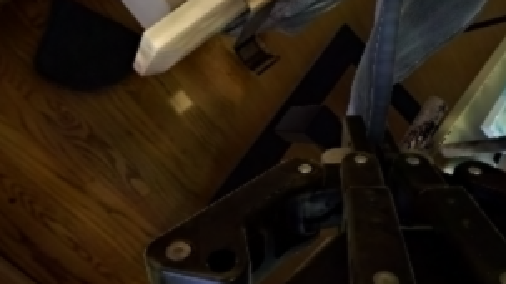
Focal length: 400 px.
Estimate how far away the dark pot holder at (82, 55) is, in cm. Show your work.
Physical span ≈ 19.2 cm
Edges: (57, 86), (99, 13)
Apparent span = √((99 − 57)² + (86 − 13)²) = 84 px
Distance from the camera = focal length × physical span / apparent span = 400 × 19.2 / 84 = 91.4 cm
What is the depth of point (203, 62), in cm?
105.5
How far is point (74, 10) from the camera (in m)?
0.908
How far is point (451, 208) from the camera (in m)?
0.100
